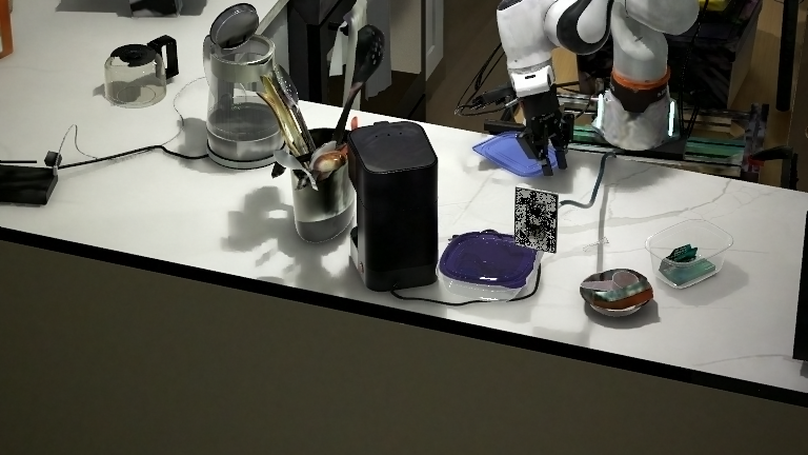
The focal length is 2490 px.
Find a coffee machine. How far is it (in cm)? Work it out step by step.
Location: (406, 211)
Edges: (356, 207), (437, 204)
Span in pixels = sqrt((437 - 356)**2 + (207 - 204)**2) = 81 px
Real span ~ 14.8 cm
Distance from the camera = focal length * real span / span in pixels = 2490 * 14.8 / 81 = 455.0 cm
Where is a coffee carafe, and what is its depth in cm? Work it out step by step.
Location: (143, 73)
Edges: (139, 44), (144, 107)
Span in pixels = sqrt((144 - 139)**2 + (107 - 44)**2) = 63 px
Real span ~ 13.5 cm
Distance from the camera = focal length * real span / span in pixels = 2490 * 13.5 / 63 = 533.6 cm
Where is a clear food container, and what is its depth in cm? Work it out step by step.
Location: (695, 236)
Edges: (652, 269), (726, 232)
Span in pixels = sqrt((726 - 652)**2 + (269 - 232)**2) = 83 px
Real span ~ 15.5 cm
Distance from the camera = focal length * real span / span in pixels = 2490 * 15.5 / 83 = 465.0 cm
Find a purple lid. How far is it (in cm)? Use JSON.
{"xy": [462, 259], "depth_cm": 452.5}
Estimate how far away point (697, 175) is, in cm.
485.9
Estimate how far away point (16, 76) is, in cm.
520.3
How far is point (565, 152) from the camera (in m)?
4.859
